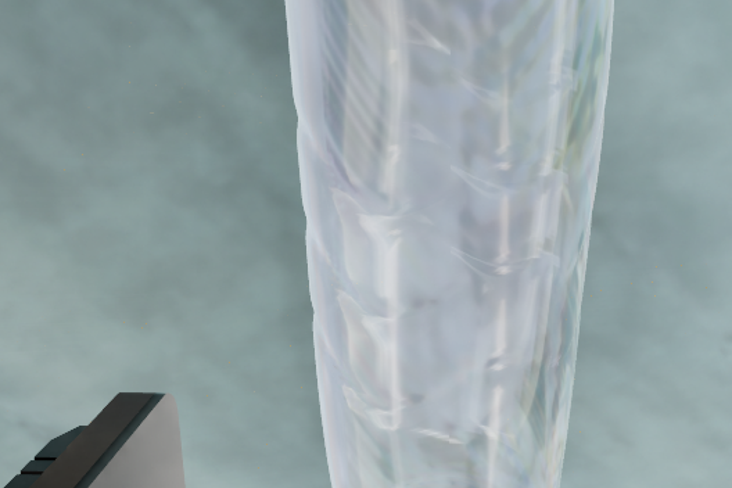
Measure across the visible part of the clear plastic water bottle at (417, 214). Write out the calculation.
Real span: about 5.3 cm
Edge pixels: (305, 214), (591, 214)
Span in the image = 591 - 305 = 286 px
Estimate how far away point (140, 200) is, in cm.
24.3
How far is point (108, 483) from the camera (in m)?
0.124
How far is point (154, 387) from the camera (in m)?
0.280
